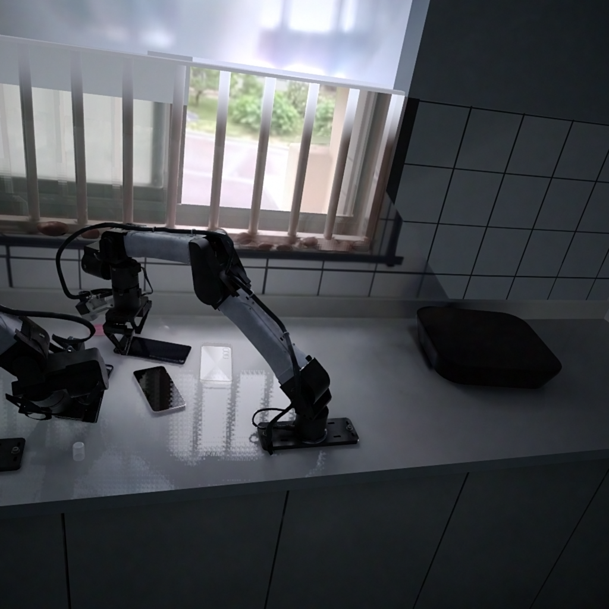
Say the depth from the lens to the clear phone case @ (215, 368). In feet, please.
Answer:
4.2 feet
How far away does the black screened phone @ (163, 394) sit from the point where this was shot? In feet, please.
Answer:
3.8 feet
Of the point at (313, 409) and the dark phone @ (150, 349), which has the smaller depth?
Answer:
the point at (313, 409)
